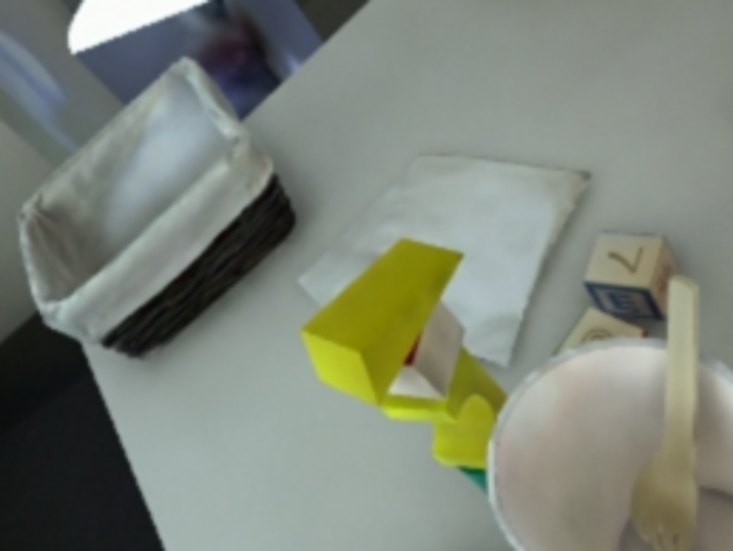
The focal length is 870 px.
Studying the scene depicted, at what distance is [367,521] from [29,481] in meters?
0.654

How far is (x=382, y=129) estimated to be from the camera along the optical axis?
2.007 feet

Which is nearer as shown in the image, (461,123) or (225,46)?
(461,123)

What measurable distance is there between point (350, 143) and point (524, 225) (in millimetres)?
162

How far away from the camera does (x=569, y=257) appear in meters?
0.488

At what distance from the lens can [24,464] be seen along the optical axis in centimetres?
99.6

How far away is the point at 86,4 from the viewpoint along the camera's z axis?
1.123 meters

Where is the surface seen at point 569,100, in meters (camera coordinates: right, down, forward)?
(0.119, -0.105, 0.545)

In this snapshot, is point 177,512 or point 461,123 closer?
point 177,512

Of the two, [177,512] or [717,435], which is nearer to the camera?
[717,435]

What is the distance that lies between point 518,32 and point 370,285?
0.335m

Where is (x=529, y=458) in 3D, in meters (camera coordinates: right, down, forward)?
(0.059, 0.067, 0.340)

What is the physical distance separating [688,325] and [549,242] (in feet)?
0.677

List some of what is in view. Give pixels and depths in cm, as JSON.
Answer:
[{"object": "dark basket", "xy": [95, 282], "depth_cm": 53.3}]

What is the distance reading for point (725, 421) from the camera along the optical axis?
330mm

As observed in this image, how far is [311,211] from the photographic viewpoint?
1.978 ft

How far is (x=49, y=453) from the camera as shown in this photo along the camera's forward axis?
98.5 centimetres

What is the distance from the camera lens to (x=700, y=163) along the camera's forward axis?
1.578ft
